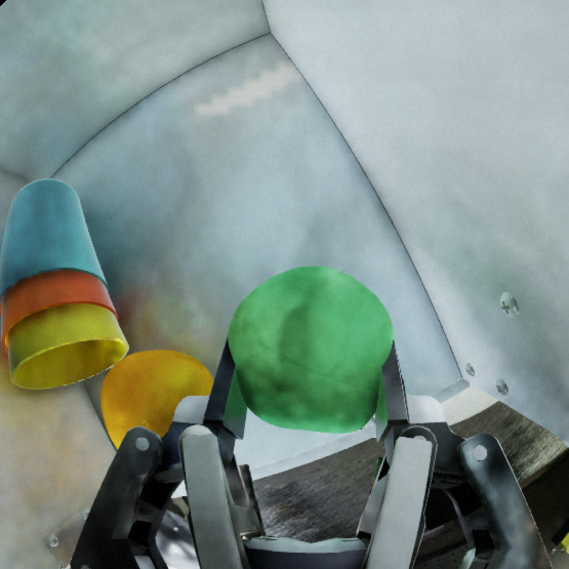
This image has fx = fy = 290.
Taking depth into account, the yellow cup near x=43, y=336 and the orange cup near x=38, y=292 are 2.2 centimetres apart.
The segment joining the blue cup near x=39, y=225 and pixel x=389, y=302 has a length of 19.9 centimetres.
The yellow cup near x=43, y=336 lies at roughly 10.4 centimetres from the camera.
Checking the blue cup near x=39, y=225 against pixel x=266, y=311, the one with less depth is pixel x=266, y=311.
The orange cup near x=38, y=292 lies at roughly 11.0 centimetres from the camera.
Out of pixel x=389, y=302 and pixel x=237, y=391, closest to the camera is pixel x=237, y=391.
